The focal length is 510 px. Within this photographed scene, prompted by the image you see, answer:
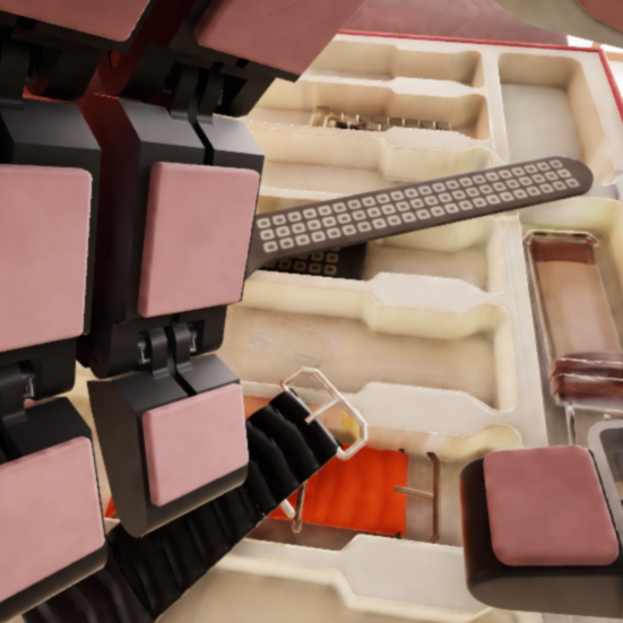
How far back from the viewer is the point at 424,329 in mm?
183

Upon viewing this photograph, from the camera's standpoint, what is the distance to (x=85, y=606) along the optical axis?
13.0 cm

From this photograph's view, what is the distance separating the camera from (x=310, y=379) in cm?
17.9

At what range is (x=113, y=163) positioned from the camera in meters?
0.092

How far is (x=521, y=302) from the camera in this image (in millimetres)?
175

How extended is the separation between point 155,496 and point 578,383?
13.4cm

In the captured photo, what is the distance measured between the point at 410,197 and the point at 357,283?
0.047m

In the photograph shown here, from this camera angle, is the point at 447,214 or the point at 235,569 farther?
the point at 447,214

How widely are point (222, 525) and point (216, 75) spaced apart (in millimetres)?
107

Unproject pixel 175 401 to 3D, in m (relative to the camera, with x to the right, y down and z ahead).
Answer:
(-0.028, 0.018, 0.108)

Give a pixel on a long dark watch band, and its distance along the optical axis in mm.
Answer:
(461,192), 202 mm

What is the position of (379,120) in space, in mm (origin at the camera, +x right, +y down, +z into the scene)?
(35, -99, 257)

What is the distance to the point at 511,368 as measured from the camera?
0.162m

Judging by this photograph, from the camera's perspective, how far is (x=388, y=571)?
0.131 m

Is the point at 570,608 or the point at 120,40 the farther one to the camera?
the point at 570,608

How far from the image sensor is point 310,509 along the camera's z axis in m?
0.151

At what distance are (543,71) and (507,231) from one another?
142 millimetres

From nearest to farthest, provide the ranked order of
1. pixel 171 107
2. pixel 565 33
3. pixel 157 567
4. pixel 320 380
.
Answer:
1. pixel 565 33
2. pixel 171 107
3. pixel 157 567
4. pixel 320 380

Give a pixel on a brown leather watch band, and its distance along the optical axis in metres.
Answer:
(586, 325), 0.181 metres
